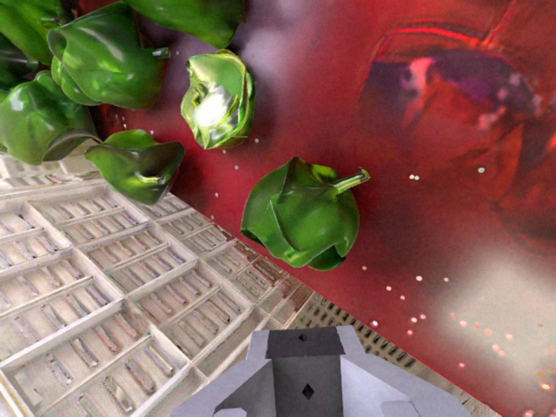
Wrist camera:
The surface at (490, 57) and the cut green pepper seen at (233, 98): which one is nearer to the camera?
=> The surface at (490, 57).
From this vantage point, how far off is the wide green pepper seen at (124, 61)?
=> 239mm.
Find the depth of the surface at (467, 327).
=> 214mm.
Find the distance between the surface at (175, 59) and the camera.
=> 273mm.
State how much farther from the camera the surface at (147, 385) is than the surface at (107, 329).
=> 105mm.
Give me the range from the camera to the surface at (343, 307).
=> 259mm.
